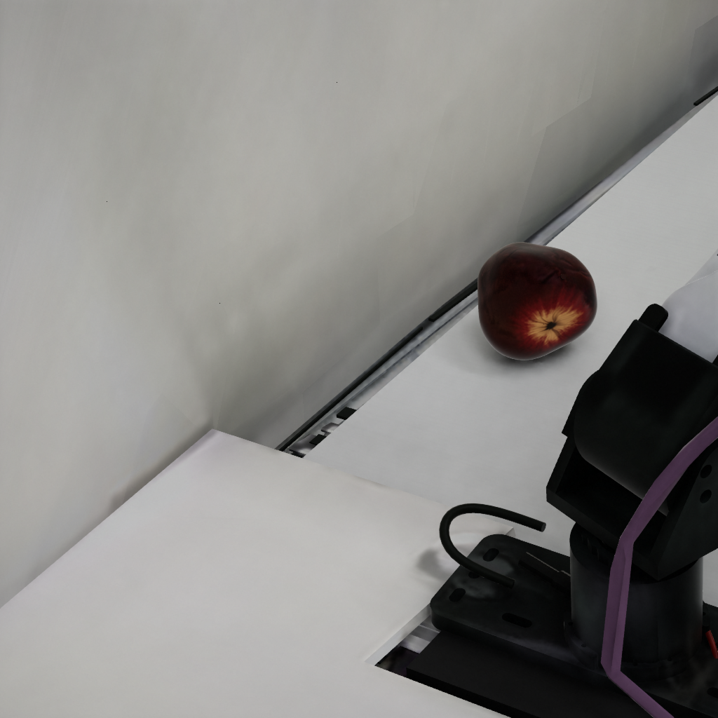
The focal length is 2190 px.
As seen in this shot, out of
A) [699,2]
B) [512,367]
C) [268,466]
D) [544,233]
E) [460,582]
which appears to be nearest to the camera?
[460,582]

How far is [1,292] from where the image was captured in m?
1.056

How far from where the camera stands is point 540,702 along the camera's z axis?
1.042 metres

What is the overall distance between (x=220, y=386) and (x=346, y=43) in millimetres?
213

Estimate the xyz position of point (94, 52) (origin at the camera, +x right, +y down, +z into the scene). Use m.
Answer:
(-0.129, -0.150, 1.072)

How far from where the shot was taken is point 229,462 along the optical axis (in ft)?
4.004

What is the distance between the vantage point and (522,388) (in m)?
1.292

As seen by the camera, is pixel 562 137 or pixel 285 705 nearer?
pixel 285 705

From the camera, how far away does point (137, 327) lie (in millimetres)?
1162

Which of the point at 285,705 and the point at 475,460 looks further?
the point at 475,460

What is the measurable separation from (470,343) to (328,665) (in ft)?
1.076

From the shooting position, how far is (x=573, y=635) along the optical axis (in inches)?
41.56

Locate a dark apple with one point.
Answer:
(557, 310)

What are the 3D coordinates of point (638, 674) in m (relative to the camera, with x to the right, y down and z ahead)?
(0.132, 0.149, 1.036)

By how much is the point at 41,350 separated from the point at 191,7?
19.5cm

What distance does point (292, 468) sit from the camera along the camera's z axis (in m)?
1.213

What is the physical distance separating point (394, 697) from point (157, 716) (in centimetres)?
11.3

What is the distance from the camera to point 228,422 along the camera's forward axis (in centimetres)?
126.5
